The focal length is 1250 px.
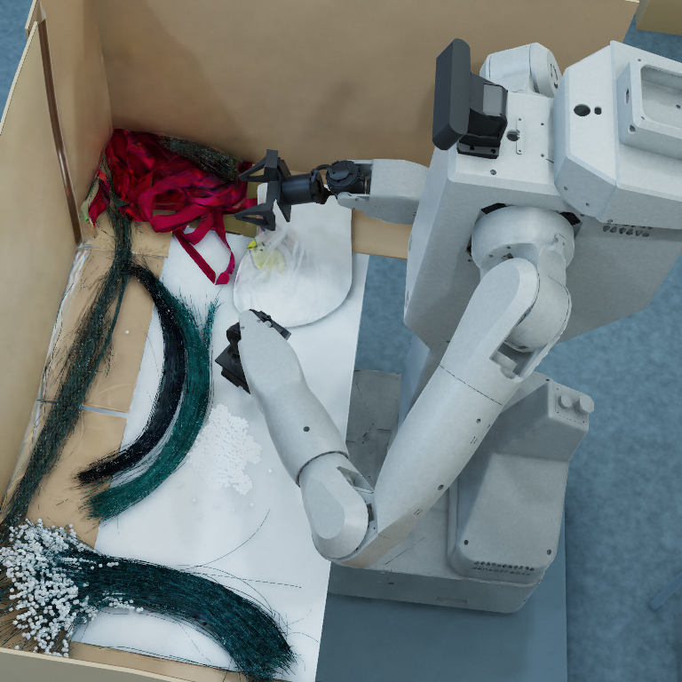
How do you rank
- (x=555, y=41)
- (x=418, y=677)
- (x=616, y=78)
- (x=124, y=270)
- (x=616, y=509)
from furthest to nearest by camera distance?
(x=616, y=509) > (x=418, y=677) > (x=124, y=270) > (x=555, y=41) > (x=616, y=78)

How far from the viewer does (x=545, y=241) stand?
1842 mm

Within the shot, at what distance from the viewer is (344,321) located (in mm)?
2473

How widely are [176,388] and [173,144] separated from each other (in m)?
0.56

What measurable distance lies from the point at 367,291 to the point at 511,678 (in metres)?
1.09

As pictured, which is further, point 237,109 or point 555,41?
point 237,109

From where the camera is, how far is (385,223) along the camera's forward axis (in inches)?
102.20

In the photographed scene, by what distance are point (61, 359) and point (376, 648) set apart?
1074 millimetres

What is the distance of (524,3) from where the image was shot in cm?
216.7

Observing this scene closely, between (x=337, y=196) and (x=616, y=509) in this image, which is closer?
(x=337, y=196)

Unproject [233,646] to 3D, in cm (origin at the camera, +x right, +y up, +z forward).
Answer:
(-18.1, -51.1, 209.7)

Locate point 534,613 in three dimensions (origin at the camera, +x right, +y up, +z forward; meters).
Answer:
(0.463, -0.652, 3.003)

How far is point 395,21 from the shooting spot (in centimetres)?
224.1

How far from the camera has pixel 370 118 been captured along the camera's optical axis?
247.1cm

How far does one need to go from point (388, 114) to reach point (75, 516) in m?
0.97

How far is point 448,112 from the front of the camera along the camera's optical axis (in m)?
1.74

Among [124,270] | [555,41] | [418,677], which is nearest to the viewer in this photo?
[555,41]

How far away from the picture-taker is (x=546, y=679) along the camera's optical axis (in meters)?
2.92

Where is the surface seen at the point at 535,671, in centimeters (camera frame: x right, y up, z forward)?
(45.4, -77.4, 293.2)

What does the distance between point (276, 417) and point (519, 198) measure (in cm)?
52.6

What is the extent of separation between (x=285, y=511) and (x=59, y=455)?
1.372 ft

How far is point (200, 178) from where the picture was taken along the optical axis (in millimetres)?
2579

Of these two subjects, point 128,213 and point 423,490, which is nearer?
point 423,490
